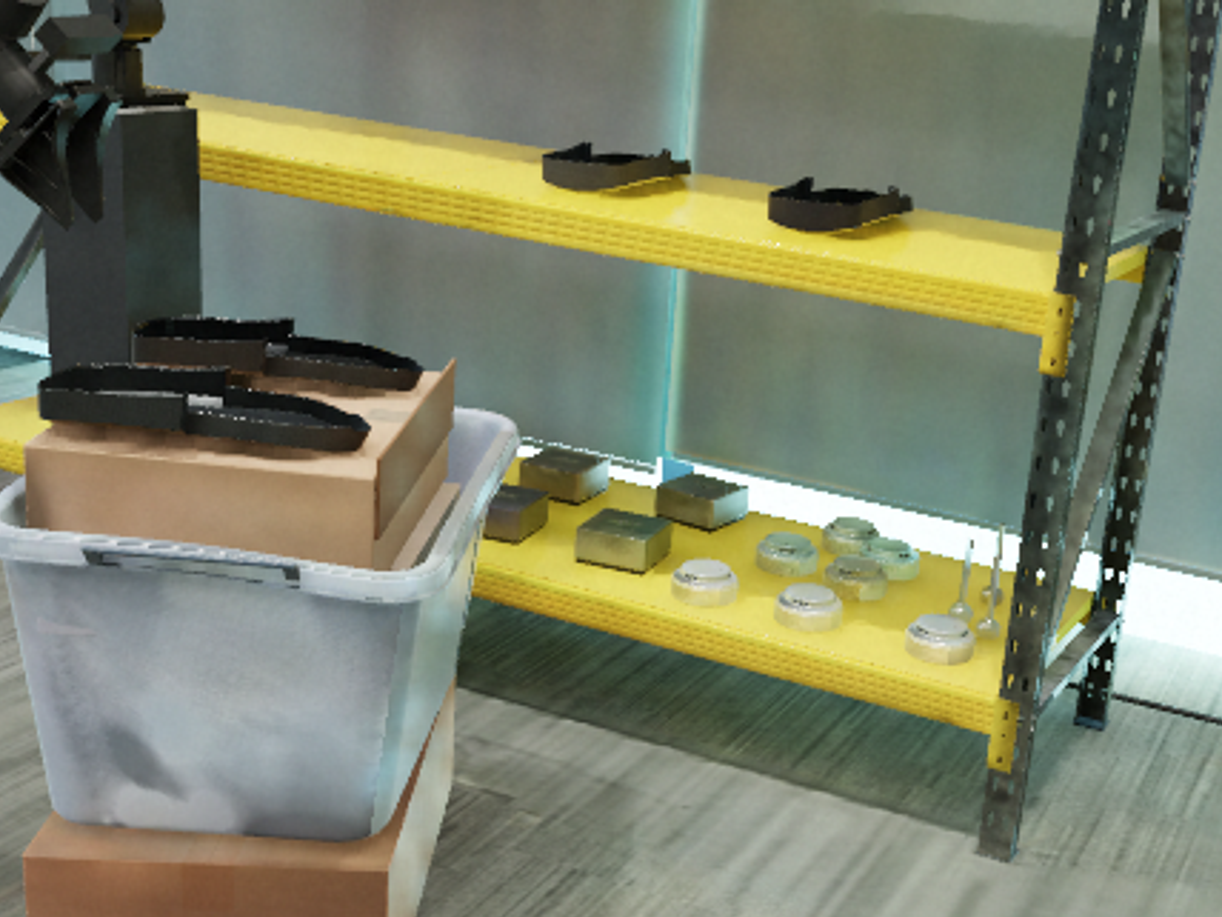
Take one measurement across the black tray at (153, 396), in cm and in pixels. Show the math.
True size: about 31.9 cm
Endpoints: (37, 384), (365, 418)
Size in the image = sqrt((365 - 37)^2 + (418 - 384)^2) = 330 px
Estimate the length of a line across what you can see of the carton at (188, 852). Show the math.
True size: about 46.0 cm
Endpoints: (22, 852), (433, 852)
Size in the image = 433 - 22 = 411 px
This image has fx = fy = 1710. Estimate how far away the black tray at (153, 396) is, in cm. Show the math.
Depth = focal length * true size / size in the image = 1710 * 31.9 / 330 = 165.3 cm
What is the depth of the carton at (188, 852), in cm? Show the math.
Depth = focal length * true size / size in the image = 1710 * 46.0 / 411 = 191.4 cm
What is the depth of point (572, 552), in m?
2.565
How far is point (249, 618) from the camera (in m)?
1.664
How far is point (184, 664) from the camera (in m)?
1.687
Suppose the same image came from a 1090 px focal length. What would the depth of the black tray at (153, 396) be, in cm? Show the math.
Depth = focal length * true size / size in the image = 1090 * 31.9 / 330 = 105.4 cm
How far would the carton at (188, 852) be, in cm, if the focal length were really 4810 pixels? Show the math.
Depth = focal length * true size / size in the image = 4810 * 46.0 / 411 = 538.3 cm
